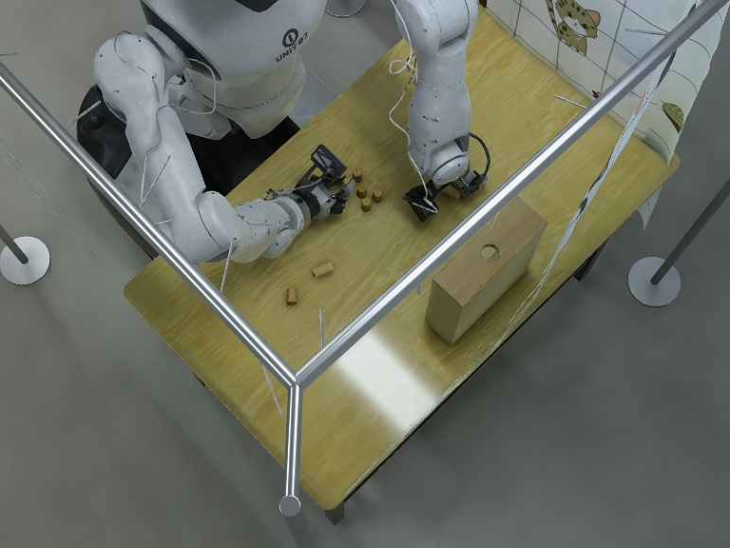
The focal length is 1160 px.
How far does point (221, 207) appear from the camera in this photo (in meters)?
1.885

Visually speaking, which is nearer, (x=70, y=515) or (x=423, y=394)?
(x=423, y=394)

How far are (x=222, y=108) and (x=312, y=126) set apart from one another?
0.231 metres

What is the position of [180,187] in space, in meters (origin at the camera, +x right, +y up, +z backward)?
(-0.299, 0.139, -1.866)

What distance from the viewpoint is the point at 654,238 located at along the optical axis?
3.170 meters

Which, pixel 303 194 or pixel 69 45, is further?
pixel 69 45

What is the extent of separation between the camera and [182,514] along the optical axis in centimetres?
292.3

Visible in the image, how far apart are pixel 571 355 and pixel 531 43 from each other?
36.71 inches

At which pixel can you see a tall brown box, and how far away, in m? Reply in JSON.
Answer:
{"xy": [468, 288], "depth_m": 2.061}

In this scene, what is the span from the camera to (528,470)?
2968 millimetres

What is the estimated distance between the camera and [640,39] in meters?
2.157

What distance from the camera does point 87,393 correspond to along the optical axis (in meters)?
3.019

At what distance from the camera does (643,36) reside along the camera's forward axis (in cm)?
214.5

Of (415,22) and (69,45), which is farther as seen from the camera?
(69,45)

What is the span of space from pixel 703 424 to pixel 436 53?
151.2 centimetres

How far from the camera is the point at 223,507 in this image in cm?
292.9

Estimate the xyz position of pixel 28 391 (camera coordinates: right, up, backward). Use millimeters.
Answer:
(-884, -309, -3019)

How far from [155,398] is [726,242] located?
62.38 inches
